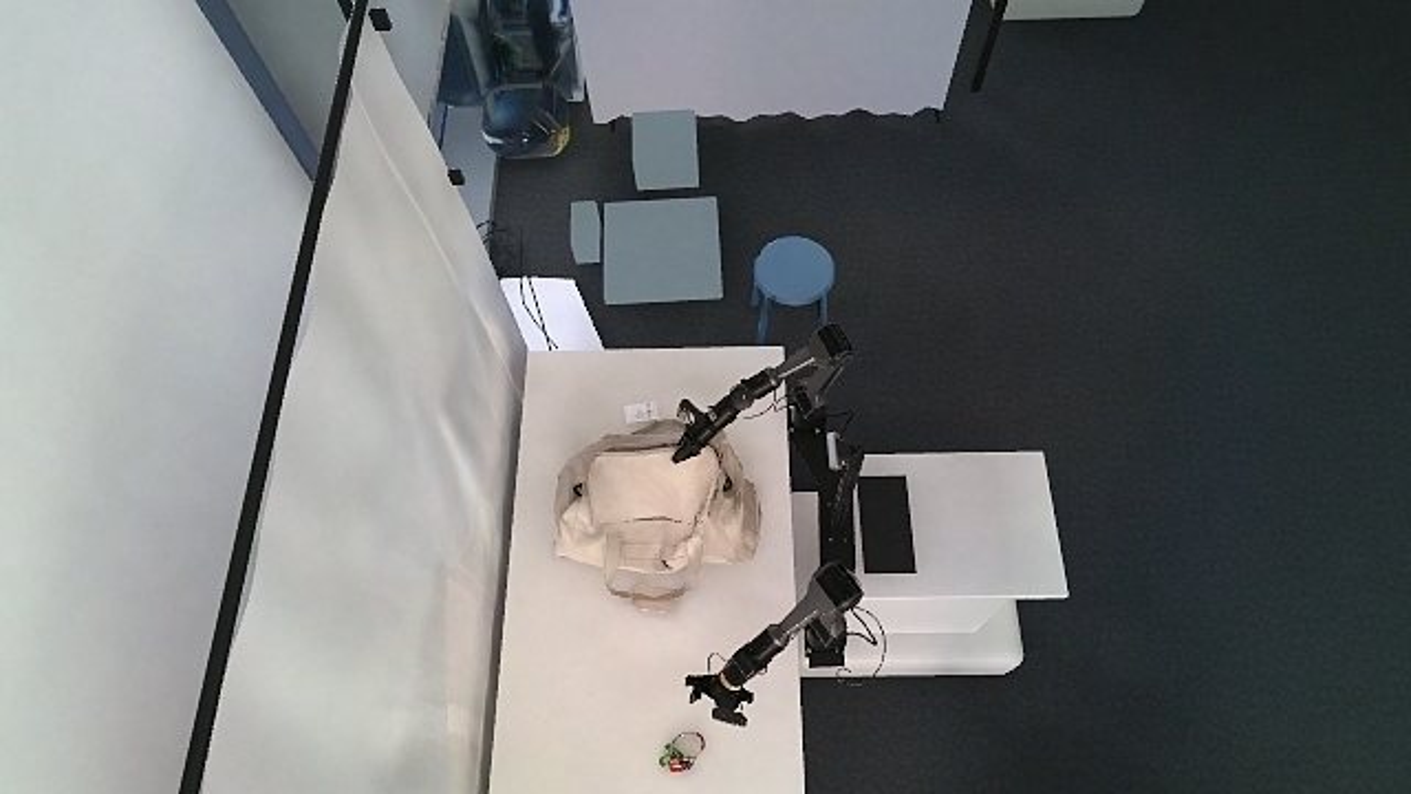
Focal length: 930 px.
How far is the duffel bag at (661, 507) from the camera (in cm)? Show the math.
True size ~ 47.5 cm
Endpoints: (579, 560), (738, 459)
Apparent size = sqrt((738 - 579)**2 + (560 - 459)**2) = 188 px
Distance = focal length * true size / apparent size = 930 * 47.5 / 188 = 235.0 cm
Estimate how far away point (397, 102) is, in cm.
186.5
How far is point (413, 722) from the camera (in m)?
1.809
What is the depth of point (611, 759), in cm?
222.2
